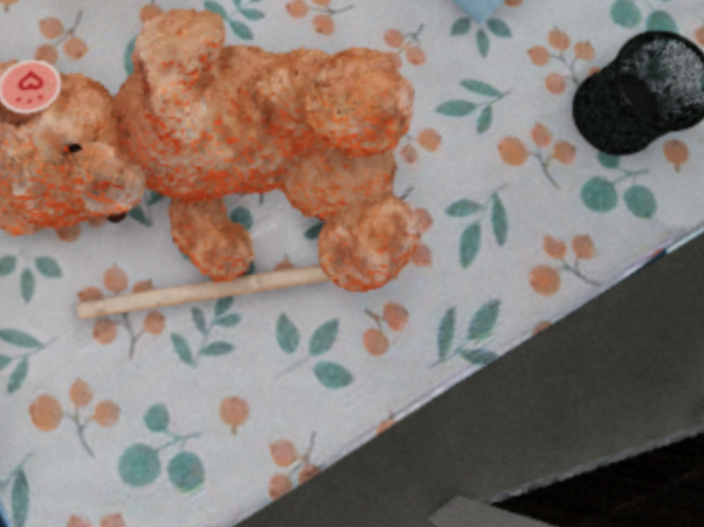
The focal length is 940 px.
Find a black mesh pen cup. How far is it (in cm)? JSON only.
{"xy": [636, 121], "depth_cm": 80.4}
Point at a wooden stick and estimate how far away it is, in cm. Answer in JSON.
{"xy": [265, 282], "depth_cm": 81.1}
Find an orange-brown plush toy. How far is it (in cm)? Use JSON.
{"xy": [261, 121], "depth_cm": 74.9}
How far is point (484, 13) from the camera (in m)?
0.883
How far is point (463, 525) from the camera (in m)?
1.332
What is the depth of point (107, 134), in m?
0.758
